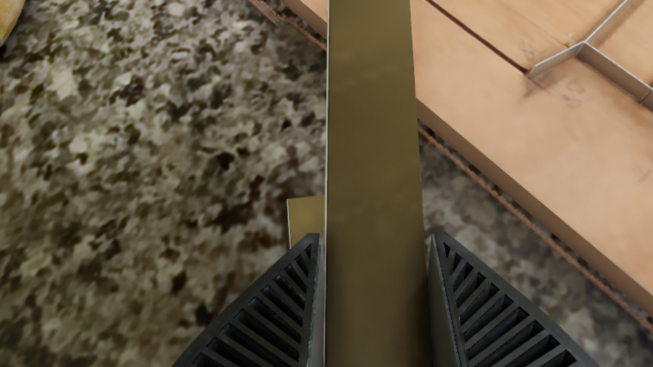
> Report the depth difference of point (159, 184) with respect to point (623, 254).
4.1 cm
> Is point (205, 313) in front of the olive brown strip seen at (374, 189), as seen from the camera? True or false?
false
> Tell me if point (271, 219) is nearer to the camera than 10 cm. True or false?
false
